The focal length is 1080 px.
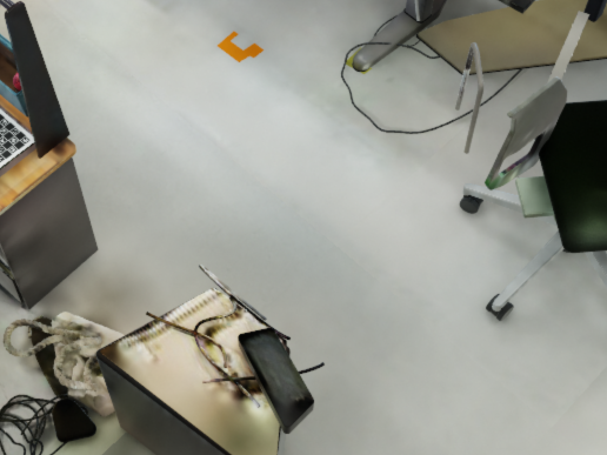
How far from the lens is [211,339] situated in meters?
2.506

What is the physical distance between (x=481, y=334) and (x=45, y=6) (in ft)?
6.033

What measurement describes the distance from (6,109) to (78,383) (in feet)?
2.479

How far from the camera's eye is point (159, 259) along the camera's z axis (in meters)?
3.171

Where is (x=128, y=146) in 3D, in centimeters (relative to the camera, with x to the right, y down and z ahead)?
(-54.8, -25.5, 337.5)

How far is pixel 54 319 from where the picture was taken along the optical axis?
3.025m

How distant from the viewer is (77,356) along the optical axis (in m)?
2.960

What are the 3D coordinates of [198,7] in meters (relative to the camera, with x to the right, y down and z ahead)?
(-0.359, -0.751, 3.675)

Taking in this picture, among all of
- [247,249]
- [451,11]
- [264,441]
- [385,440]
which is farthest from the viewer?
[451,11]

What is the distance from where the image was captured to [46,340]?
2.955 meters

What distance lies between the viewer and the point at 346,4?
3696mm

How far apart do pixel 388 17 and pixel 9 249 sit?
1.570 metres

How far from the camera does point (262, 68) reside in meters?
3.545

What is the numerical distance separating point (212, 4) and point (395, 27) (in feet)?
2.074

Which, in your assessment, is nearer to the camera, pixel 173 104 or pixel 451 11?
pixel 173 104

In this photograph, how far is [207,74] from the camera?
352.7 cm

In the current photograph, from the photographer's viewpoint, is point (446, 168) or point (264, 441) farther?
point (446, 168)
